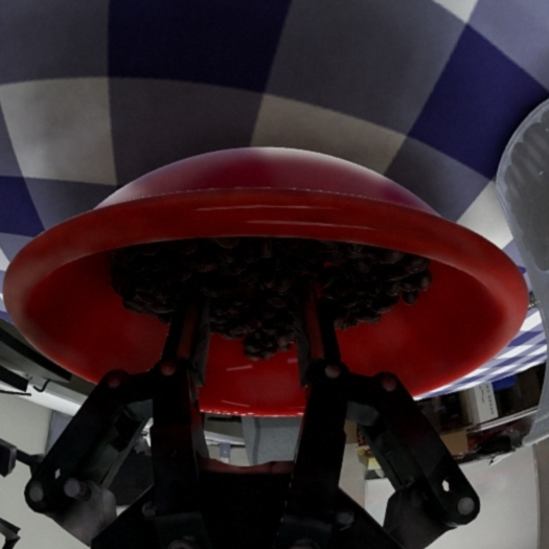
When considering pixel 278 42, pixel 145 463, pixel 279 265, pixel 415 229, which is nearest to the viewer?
pixel 415 229

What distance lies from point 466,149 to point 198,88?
8.5 centimetres

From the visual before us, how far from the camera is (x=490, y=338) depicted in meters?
0.074

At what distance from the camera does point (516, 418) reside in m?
1.200

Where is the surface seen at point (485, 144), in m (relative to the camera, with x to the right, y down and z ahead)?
(0.071, -0.042, 0.078)

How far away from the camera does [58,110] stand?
0.067 m

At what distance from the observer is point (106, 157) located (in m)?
0.084

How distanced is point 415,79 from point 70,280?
0.382ft

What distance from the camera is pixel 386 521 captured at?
0.068 metres

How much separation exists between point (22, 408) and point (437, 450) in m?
1.674

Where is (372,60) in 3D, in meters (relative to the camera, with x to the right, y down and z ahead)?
(0.025, -0.053, 0.061)

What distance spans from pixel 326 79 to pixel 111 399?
0.112 meters

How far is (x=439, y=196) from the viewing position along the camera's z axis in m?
0.099

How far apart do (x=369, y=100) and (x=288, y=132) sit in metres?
0.025

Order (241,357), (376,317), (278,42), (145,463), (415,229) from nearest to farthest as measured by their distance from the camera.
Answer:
1. (415,229)
2. (278,42)
3. (376,317)
4. (241,357)
5. (145,463)

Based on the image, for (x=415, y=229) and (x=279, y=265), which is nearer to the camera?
(x=415, y=229)

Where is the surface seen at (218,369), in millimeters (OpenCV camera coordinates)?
(-31, 53, 161)

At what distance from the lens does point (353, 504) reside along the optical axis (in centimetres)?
6.4

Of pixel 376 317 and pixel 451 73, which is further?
pixel 376 317

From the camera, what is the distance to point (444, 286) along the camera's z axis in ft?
0.314

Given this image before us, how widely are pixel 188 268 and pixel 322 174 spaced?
0.231 ft

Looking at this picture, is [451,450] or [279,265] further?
[451,450]

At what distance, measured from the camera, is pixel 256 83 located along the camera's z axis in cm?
6.7
